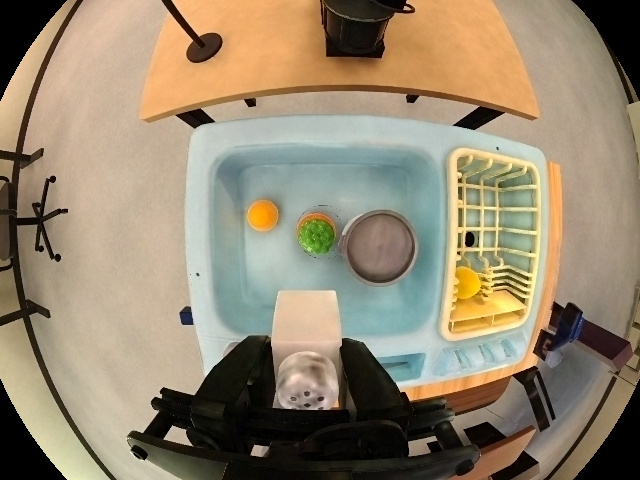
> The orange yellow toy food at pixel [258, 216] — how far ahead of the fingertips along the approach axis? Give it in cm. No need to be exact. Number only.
12
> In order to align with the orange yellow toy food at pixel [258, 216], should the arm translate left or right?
left
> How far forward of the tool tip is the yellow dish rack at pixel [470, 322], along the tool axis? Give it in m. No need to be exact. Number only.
0.11
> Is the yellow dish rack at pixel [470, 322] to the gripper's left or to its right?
right
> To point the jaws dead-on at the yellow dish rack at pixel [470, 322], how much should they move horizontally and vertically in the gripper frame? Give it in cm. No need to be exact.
17 right, 5 down
